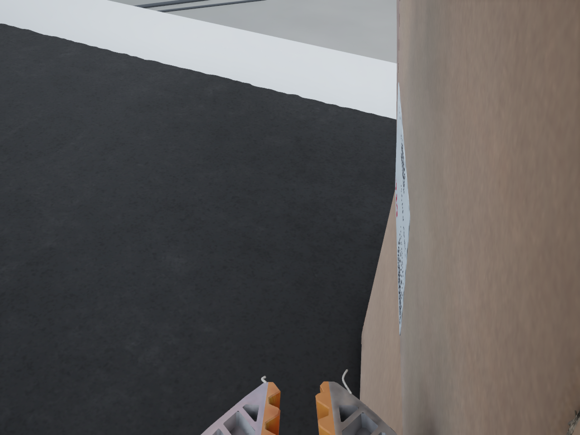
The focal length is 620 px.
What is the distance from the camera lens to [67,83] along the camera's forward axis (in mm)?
459

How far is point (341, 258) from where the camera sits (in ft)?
1.075

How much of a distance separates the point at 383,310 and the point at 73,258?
174 millimetres

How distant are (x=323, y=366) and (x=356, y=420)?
19.0cm

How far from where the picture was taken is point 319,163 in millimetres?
396

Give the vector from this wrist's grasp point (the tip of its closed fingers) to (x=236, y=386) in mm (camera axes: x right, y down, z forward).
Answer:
(-23, 40, 165)

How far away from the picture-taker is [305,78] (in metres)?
0.518

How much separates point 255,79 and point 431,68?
0.422m

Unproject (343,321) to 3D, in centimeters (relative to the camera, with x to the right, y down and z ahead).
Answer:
(2.6, 4.9, 29.3)

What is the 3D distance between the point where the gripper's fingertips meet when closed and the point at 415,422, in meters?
0.033

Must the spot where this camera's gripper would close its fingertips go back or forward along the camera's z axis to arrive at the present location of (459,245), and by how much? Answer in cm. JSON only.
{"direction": "back", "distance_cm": 2.1}

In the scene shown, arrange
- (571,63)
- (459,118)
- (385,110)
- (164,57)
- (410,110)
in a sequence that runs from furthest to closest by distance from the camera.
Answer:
1. (164,57)
2. (385,110)
3. (410,110)
4. (459,118)
5. (571,63)

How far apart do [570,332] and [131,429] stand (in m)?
0.233

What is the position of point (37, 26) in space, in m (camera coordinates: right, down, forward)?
(-0.232, -0.176, 0.567)

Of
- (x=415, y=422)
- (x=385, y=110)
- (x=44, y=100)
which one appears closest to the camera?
(x=415, y=422)

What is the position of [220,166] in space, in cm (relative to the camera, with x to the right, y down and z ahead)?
(-4.4, -3.2, 38.8)

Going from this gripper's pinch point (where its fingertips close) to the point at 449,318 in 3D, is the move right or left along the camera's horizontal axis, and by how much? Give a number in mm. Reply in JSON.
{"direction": "right", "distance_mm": 20}

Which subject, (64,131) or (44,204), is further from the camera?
(64,131)

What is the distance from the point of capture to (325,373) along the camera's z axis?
269 millimetres

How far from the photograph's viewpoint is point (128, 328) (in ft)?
0.925

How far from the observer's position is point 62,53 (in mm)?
499

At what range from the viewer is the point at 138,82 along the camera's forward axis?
0.468m

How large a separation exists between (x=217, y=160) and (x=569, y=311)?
363 mm

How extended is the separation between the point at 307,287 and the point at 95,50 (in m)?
0.312

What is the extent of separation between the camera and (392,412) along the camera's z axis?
0.554 feet

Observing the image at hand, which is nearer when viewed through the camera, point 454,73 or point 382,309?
point 454,73

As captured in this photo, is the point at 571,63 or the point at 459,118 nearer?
the point at 571,63
